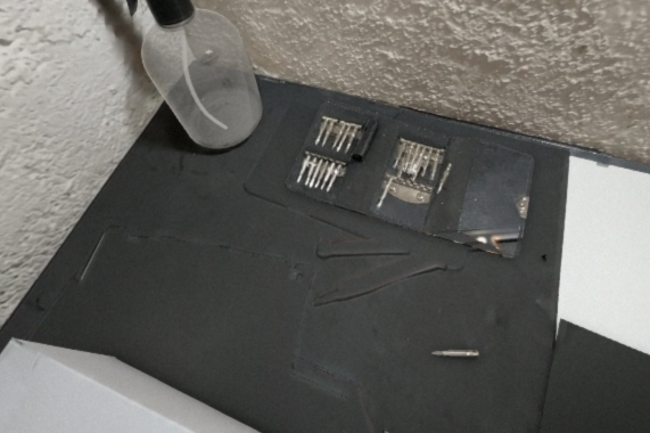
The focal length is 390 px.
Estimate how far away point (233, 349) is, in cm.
29.1
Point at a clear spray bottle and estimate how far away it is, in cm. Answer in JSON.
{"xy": [204, 62], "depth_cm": 30.5}
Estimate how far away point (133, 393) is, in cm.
21.1
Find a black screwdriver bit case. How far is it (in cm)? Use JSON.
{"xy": [389, 190], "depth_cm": 34.1}
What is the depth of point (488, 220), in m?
0.320
